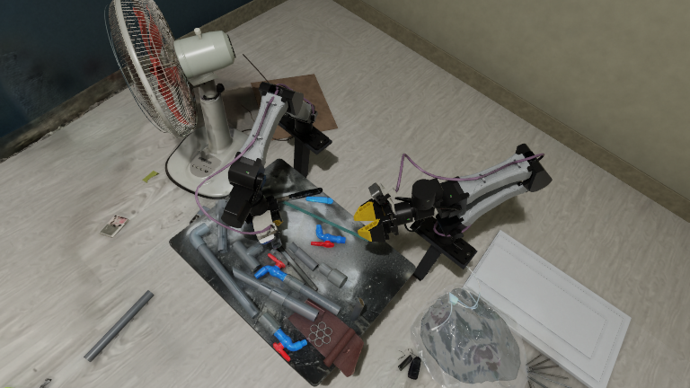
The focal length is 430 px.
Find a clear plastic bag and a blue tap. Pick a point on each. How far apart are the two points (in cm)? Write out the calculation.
Clear plastic bag: at (472, 347), depth ≈ 137.0 cm
Blue tap: at (278, 332), depth ≈ 112.7 cm
Offset in the image plane ≈ 59.9 cm
Depth offset = 137.0 - 112.7 = 24.3 cm
Straight-line distance = sqrt(offset in the image plane^2 + depth offset^2) = sqrt(59.9^2 + 24.3^2) = 64.6 cm
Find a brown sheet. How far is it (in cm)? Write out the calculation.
Location: (338, 333)
Edges: (306, 338), (331, 313)
Span in pixels = sqrt((331 - 306)^2 + (338 - 313)^2) = 35 px
Actual span ≈ 9.6 cm
Distance = focal length * actual span / span in pixels = 430 * 9.6 / 35 = 117.9 cm
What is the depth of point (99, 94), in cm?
183.7
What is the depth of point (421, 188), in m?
1.02
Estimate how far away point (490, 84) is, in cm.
214.8
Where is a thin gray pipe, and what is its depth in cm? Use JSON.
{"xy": [97, 350], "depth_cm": 130.5}
